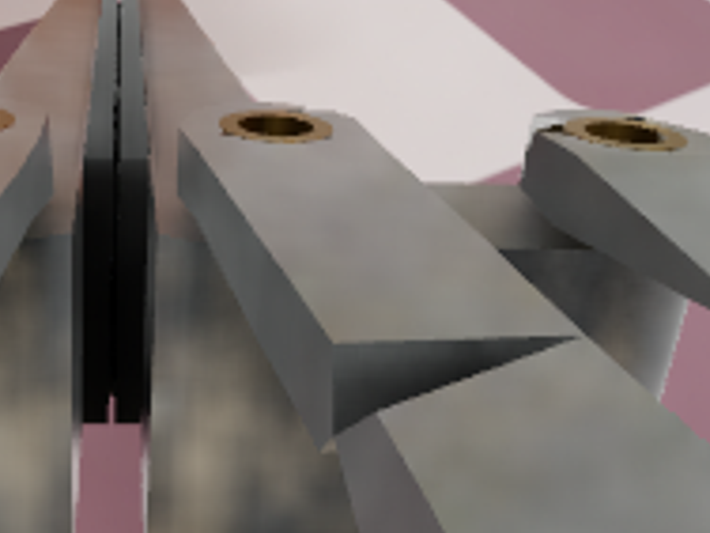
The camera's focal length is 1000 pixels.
**Question:** So how far away from us is the surface at (92, 164) in this picture (m)? Number only.
**Answer:** 0.062

**Question:** How far back from the lens is the surface at (171, 240) (m)? Number only.
**Answer:** 0.049

**Question:** Depth reading at the surface at (387, 515) (m)? Number only.
**Answer:** 0.027

